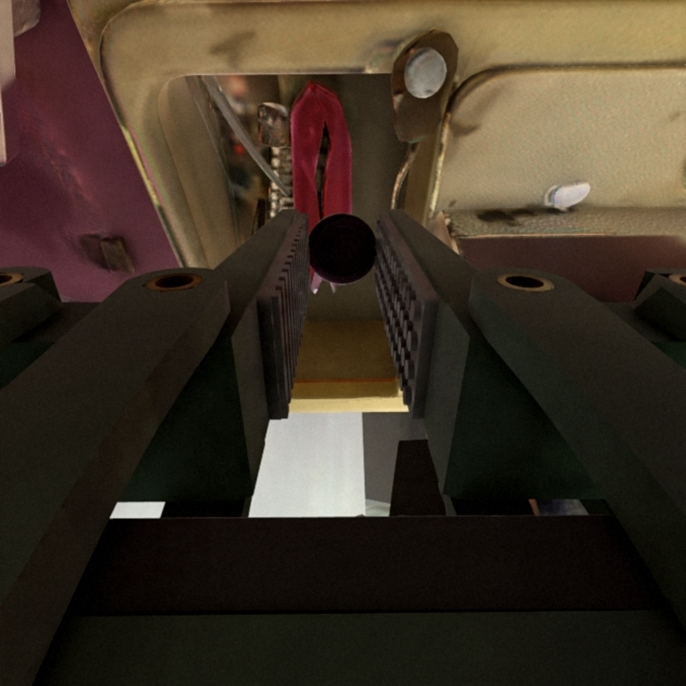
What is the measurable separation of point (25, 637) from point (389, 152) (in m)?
0.199

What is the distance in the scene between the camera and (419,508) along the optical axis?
116 mm

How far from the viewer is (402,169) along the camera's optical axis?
148 mm

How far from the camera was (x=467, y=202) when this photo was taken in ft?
0.481

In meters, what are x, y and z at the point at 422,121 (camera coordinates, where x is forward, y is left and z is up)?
(0.123, -0.025, 0.069)

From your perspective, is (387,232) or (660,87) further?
(660,87)

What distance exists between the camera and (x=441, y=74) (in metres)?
0.106

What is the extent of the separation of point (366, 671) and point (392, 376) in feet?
0.832

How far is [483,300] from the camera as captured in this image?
4.1 cm

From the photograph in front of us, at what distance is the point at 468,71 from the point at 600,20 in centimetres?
3.5

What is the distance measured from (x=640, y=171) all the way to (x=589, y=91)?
3.9 cm

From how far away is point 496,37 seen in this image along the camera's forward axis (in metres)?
0.109

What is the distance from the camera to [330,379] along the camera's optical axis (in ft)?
0.878

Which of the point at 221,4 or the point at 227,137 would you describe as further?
the point at 227,137

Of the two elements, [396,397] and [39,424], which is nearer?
[39,424]

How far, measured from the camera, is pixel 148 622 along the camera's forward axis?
1.7 centimetres

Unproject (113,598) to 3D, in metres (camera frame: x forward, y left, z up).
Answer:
(0.019, 0.011, -0.012)
